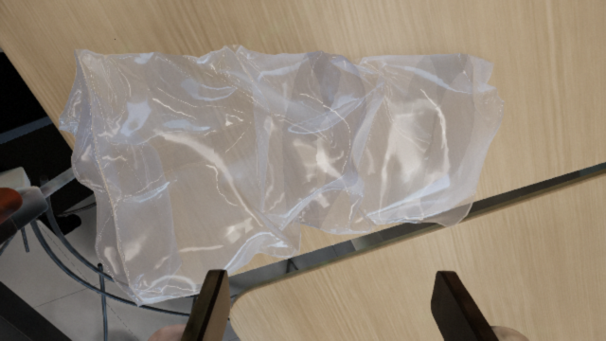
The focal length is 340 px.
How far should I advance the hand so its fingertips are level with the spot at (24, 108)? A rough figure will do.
26 centimetres
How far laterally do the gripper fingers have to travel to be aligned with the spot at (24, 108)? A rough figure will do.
Left: 33 centimetres
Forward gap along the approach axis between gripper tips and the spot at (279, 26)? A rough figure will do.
17 centimetres
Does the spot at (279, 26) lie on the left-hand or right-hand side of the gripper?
Left
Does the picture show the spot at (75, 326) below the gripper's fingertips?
Yes
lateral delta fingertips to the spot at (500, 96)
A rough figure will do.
Right: 16 centimetres
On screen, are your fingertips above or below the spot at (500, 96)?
Below
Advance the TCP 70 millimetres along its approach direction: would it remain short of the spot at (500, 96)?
Yes
